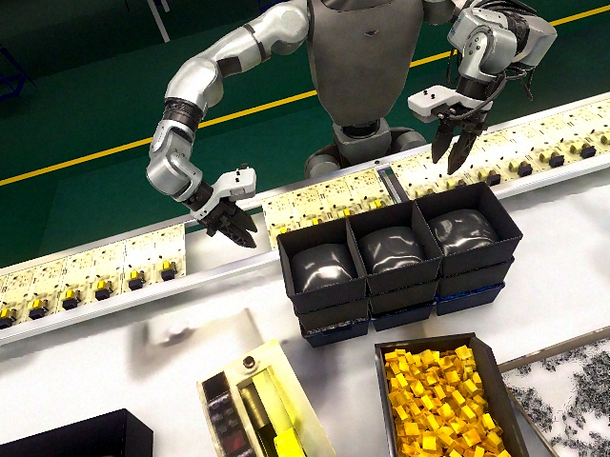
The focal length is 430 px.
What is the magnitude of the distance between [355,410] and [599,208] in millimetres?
614

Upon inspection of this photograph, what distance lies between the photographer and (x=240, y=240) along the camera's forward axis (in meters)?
0.700

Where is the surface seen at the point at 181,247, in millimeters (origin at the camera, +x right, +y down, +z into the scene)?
(-256, 39, 882)

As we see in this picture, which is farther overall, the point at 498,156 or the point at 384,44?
the point at 498,156

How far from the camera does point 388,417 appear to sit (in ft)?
1.765

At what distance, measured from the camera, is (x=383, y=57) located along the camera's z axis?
2.583 ft

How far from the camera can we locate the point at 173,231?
0.917 metres

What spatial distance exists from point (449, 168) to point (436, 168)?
0.838ft

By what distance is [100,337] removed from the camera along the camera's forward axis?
84.4cm

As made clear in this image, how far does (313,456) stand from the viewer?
486mm

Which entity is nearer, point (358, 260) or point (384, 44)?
point (358, 260)

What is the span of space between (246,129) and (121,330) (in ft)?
5.872

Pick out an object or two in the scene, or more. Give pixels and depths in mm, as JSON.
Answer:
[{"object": "electronic component", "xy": [162, 258], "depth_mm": 871}, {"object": "metal rail", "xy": [245, 264], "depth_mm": 819}, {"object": "shallow white tray", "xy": [560, 384], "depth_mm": 618}]

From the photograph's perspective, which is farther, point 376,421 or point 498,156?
point 498,156

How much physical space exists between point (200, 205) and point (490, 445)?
51.2 cm

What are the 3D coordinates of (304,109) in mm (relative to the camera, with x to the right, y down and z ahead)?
(-3, -701, 2491)

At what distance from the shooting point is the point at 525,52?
64.0cm

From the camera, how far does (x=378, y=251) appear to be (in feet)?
2.158
